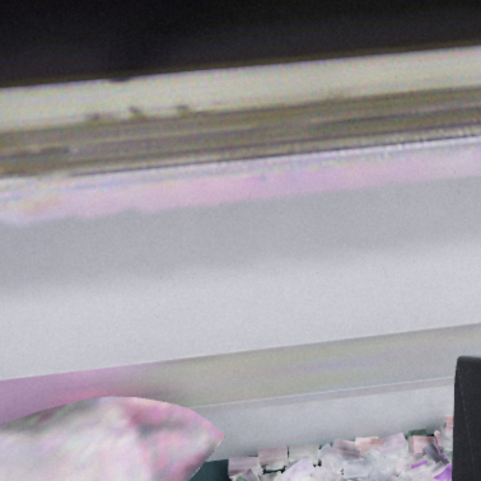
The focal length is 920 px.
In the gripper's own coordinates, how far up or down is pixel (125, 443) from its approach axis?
down 76 millimeters
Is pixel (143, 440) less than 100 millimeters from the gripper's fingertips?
no
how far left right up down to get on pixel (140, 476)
left 37 millimeters; down 84 millimeters
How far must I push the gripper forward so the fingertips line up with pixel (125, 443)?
roughly 143 millimeters
